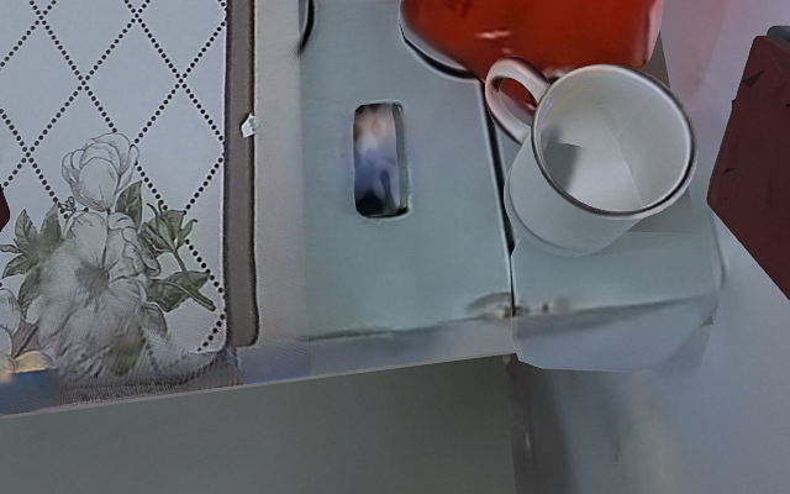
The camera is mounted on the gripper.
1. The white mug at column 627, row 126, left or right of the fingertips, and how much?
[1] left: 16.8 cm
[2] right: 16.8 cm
[2] right: 16.8 cm
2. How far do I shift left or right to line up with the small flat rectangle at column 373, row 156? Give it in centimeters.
right: 1.0 cm
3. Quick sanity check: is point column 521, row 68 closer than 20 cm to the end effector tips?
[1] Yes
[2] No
[2] No
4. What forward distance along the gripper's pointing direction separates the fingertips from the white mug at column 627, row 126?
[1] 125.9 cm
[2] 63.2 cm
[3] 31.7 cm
[3] 31.7 cm
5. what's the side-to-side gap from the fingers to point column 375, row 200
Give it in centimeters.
right: 1.0 cm
